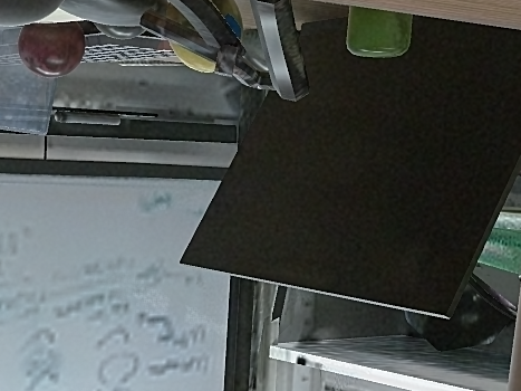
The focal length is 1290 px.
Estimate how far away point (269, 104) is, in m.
0.99
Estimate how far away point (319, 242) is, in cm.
83.9
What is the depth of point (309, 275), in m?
0.83
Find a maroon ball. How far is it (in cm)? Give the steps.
Pixel: (65, 55)
Edge pixels: (17, 51), (84, 48)
Size in pixels = sqrt((84 - 17)^2 + (51 - 48)^2) = 67 px
True size ≈ 5.1 cm
Distance = focal length * true size / size in pixels = 1290 * 5.1 / 67 = 98.2 cm
